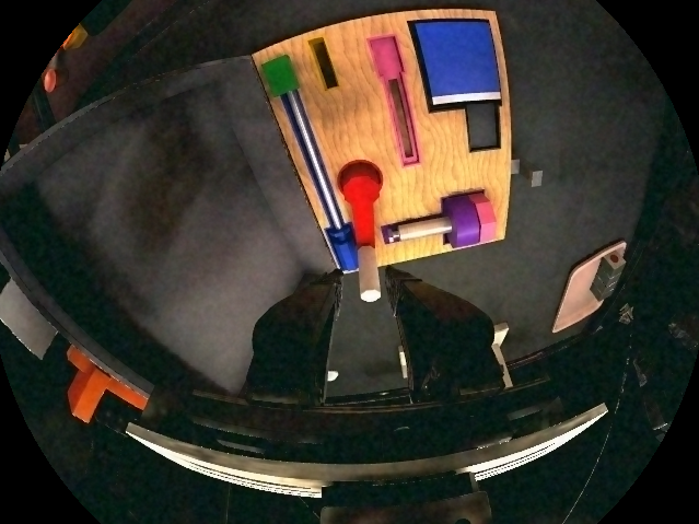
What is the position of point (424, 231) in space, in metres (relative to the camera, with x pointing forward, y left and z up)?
(0.201, -0.063, 0.026)

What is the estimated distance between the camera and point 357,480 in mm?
31

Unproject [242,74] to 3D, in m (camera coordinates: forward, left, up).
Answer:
(0.127, 0.075, 0.130)

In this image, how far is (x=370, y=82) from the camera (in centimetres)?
13.6

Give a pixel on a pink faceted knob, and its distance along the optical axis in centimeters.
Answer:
(488,234), 18.4 centimeters

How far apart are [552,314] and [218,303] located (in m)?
0.539

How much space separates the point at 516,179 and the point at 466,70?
0.420ft

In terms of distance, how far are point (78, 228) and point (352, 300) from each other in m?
0.288

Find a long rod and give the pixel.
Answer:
(345, 239)

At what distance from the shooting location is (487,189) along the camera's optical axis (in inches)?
7.38

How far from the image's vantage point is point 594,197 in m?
0.202

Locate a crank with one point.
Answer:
(359, 193)

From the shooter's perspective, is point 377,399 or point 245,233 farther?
point 377,399

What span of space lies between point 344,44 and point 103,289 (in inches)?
7.99

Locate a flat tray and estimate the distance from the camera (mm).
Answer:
(578, 309), 359 mm

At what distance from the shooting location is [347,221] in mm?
211

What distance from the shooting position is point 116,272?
0.092 meters

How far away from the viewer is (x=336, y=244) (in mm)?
221

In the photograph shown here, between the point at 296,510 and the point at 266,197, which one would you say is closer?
the point at 266,197

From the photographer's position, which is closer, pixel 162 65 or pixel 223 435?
pixel 223 435

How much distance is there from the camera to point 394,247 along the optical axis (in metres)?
0.230
